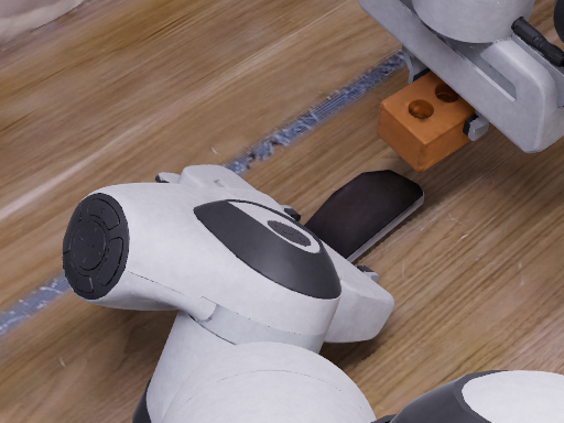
### The spot at <164, 26> is less than 2 m from camera, true? Answer yes or no.
yes

### camera to the spot at <151, 41> distance pls
Roughly is fine.
The spot at <151, 41> sits about 1.25 m away.

### What distance is there between the spot at <438, 88> and the spot at <218, 150>? Roughly is fine.
That's roughly 0.24 m.

